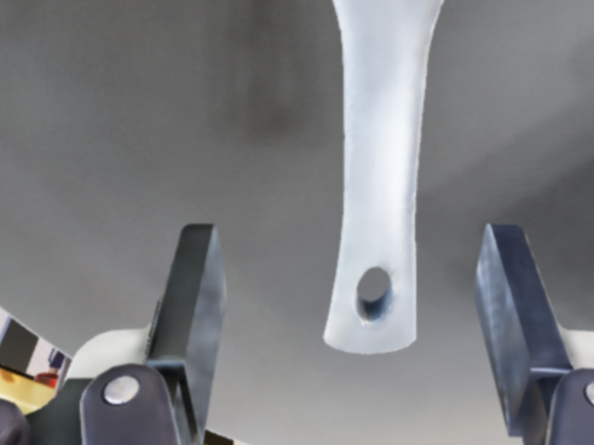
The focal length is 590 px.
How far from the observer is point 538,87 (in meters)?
0.246

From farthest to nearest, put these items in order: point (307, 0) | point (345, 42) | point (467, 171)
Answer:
point (467, 171), point (307, 0), point (345, 42)

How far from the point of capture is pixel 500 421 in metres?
0.496

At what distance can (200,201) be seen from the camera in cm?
30.6

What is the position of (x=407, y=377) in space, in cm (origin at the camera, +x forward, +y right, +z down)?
(44.2, 8.3, 11.6)

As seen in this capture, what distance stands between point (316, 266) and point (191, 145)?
10.9cm

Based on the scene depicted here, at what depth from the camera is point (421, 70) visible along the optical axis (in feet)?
0.493

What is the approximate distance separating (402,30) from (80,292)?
11.41 inches

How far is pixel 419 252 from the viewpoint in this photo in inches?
13.03

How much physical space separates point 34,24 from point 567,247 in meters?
0.284

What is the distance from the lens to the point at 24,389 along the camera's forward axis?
0.569 meters

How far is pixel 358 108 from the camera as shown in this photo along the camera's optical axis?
0.509 ft

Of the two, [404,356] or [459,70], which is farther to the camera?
[404,356]

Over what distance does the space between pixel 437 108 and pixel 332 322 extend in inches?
4.29

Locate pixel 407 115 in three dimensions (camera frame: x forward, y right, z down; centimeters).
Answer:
(15.5, 2.9, -2.8)

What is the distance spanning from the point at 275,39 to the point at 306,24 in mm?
14

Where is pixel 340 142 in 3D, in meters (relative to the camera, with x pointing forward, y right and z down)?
(0.273, 0.020, -0.037)

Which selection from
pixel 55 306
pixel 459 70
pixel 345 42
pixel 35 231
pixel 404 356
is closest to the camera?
pixel 345 42

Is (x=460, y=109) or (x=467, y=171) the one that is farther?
(x=467, y=171)

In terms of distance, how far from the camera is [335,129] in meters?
0.267

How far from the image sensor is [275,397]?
471 millimetres

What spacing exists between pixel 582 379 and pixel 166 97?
213 mm
